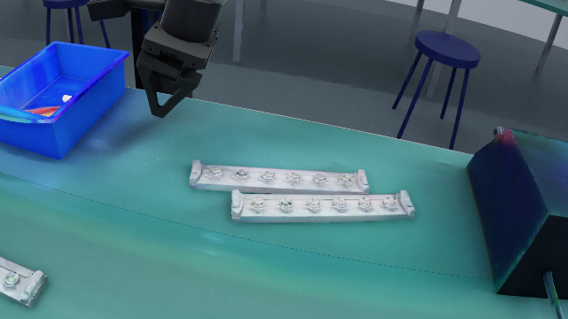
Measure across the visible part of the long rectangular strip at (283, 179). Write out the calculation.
Actual span ≈ 21.6 cm
Edges: (190, 174), (368, 184)
Span in the image = sqrt((368 - 190)^2 + (184 - 174)^2) = 178 px
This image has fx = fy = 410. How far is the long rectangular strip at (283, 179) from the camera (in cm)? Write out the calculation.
Distance from the camera = focal length * actual span / span in the image = 410 * 21.6 / 178 = 49.8 cm
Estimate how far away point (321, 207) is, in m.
0.46
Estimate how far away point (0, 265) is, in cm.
35.4
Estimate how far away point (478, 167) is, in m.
0.51
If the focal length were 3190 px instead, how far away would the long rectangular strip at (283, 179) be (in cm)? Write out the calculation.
Distance from the camera = focal length * actual span / span in the image = 3190 * 21.6 / 178 = 387.1 cm
